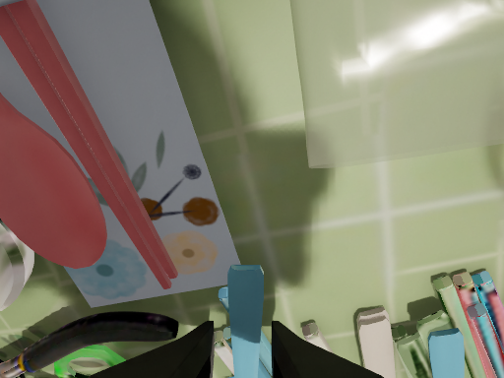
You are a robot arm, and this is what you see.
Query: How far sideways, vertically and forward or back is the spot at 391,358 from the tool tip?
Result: Right: 6.2 cm, then down: 1.5 cm, then forward: 0.8 cm
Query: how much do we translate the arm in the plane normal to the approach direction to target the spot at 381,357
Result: Right: 5.7 cm, then down: 1.4 cm
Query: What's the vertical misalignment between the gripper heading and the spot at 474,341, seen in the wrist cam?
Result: Down: 0.6 cm
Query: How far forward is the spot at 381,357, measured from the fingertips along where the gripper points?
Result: 0.6 cm
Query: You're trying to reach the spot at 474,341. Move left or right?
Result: Right
